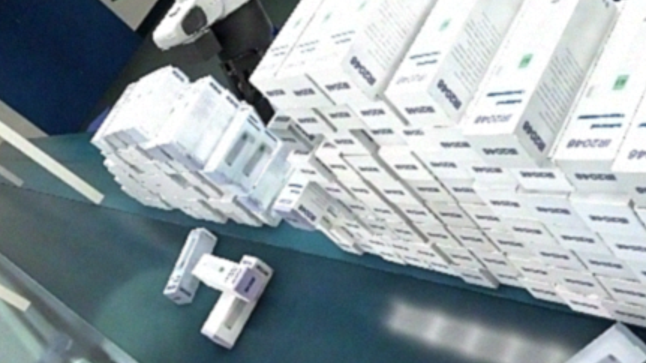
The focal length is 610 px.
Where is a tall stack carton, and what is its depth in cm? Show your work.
Position in the image: (529, 60)
Opposite edges: (505, 49), (580, 86)
Apparent size = √((580 - 505)² + (86 - 49)²) = 84 px
Real size ≈ 6.6 cm
Depth = focal length × real size / apparent size = 610 × 6.6 / 84 = 47.9 cm
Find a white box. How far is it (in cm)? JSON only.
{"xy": [224, 276], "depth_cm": 110.9}
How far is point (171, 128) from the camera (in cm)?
118.3
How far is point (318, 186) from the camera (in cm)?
80.8
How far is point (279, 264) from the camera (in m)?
1.18
